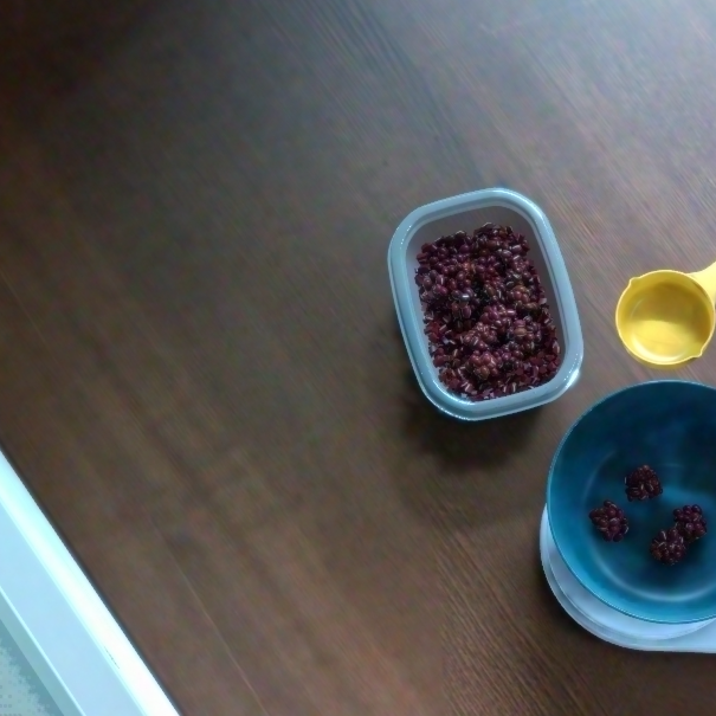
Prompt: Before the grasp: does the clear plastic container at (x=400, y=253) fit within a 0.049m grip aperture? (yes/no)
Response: No

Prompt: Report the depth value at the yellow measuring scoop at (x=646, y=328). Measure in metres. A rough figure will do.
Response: Close to 1.8m.

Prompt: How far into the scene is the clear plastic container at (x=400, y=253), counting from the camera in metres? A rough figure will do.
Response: The depth is 1.9m.

